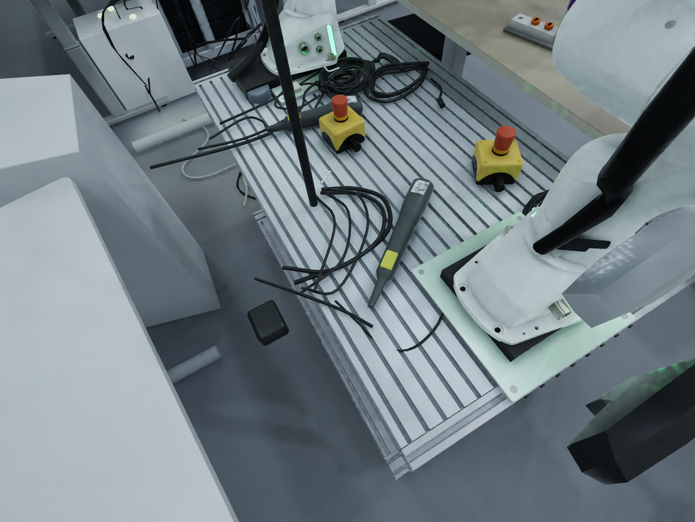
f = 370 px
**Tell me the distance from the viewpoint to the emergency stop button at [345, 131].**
Its depth is about 0.777 m.

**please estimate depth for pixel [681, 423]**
Looks like 0.229 m.

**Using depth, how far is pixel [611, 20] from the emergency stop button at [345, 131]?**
0.526 m

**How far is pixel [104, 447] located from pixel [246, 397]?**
I'd say 0.800 m.

